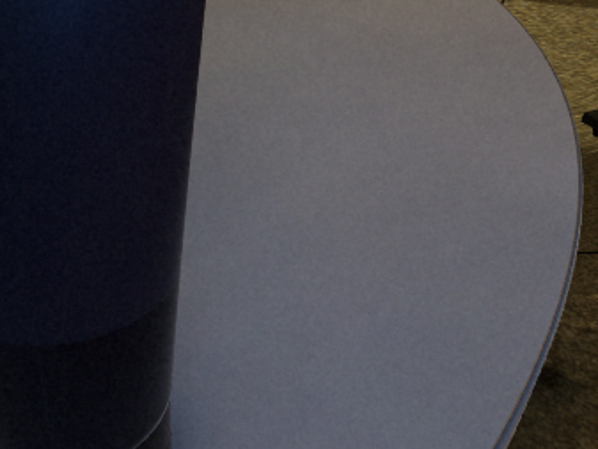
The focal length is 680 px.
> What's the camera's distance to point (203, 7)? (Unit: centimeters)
14.1
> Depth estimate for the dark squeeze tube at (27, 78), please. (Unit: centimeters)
13.1
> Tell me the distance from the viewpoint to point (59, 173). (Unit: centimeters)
14.1
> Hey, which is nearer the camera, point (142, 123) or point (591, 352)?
point (142, 123)
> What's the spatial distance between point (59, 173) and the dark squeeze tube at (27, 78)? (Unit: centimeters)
2.1
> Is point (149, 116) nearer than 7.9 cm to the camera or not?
No.
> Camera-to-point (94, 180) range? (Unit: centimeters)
14.4
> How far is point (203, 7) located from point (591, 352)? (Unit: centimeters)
132.6
